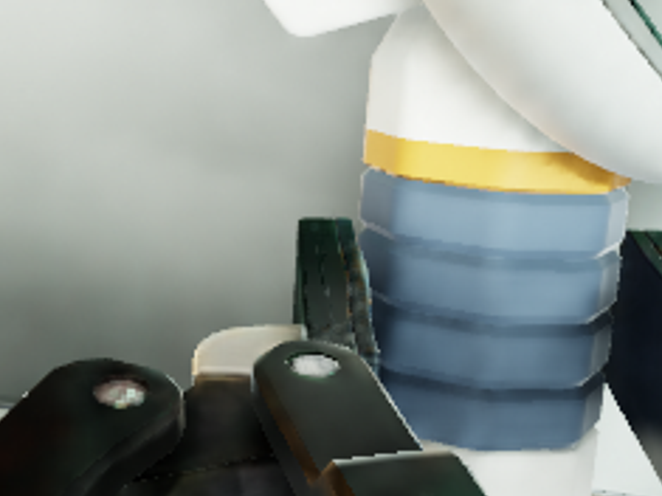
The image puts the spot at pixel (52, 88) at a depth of 10.4 in.
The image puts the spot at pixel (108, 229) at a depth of 10.7 in.
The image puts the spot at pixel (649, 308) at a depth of 6.3 in.
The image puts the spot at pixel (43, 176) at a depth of 10.5 in.
